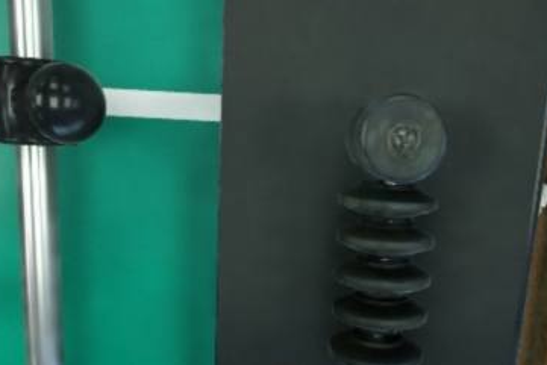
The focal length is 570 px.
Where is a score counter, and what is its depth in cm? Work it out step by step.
Pixel: (379, 137)
Edge pixels: (383, 97), (412, 183)
Apparent size = √((412 - 383)² + (183 - 97)²) = 91 px
Real size ≈ 2.6 cm
Distance from the camera = focal length · real size / apparent size = 570 · 2.6 / 91 = 16.3 cm
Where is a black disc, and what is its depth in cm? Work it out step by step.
Pixel: (375, 361)
Edge pixels: (328, 346), (422, 359)
Apparent size = √((422 - 328)² + (359 - 346)²) = 95 px
Real size ≈ 3.1 cm
Distance from the camera = focal length · real size / apparent size = 570 · 3.1 / 95 = 18.6 cm
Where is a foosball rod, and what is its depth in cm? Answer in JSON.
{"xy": [64, 102], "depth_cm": 20.3}
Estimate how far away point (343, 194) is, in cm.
17.8
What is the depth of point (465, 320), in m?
0.21
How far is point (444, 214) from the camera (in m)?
0.20
